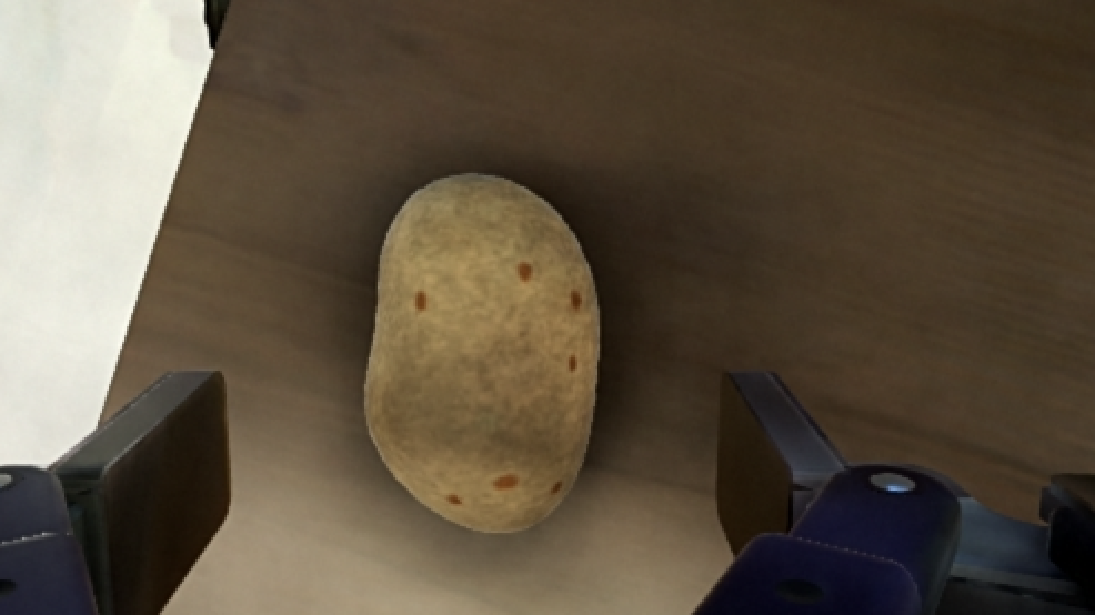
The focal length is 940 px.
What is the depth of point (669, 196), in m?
0.182
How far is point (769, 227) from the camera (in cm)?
18.2
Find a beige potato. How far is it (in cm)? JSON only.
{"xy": [520, 345], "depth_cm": 14.7}
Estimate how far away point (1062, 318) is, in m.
0.181
